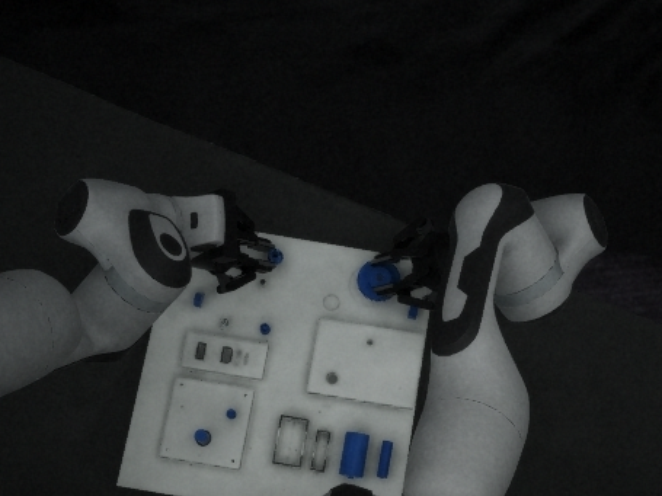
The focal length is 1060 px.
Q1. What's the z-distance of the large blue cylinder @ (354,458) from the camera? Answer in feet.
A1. Around 4.7 ft

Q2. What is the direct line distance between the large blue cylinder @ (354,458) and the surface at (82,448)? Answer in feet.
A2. Around 1.2 ft

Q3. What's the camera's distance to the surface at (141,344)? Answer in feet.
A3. Around 4.9 ft

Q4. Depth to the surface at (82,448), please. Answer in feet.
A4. Around 4.8 ft

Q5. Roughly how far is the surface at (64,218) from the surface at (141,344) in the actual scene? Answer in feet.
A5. Around 1.0 ft

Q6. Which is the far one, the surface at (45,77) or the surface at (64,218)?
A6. The surface at (45,77)

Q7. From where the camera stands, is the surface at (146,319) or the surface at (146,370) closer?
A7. The surface at (146,319)

